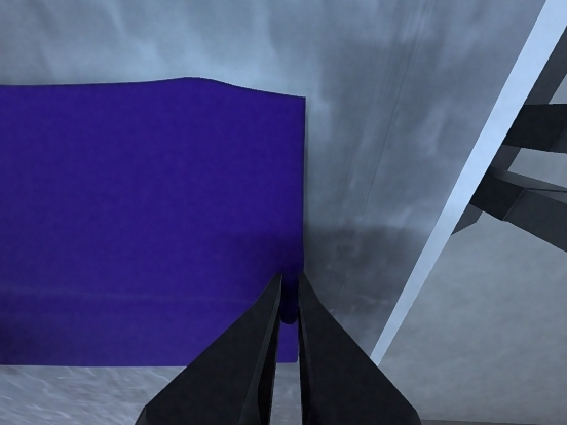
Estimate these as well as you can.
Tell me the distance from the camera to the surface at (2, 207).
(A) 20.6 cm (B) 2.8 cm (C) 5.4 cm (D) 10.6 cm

(D)

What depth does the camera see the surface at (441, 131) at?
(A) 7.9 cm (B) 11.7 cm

(A)

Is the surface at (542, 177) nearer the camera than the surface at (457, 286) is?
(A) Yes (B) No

(A)

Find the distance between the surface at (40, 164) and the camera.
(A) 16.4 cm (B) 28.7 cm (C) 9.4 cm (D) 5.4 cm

(C)

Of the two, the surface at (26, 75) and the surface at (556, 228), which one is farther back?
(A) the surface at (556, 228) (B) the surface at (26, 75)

(A)

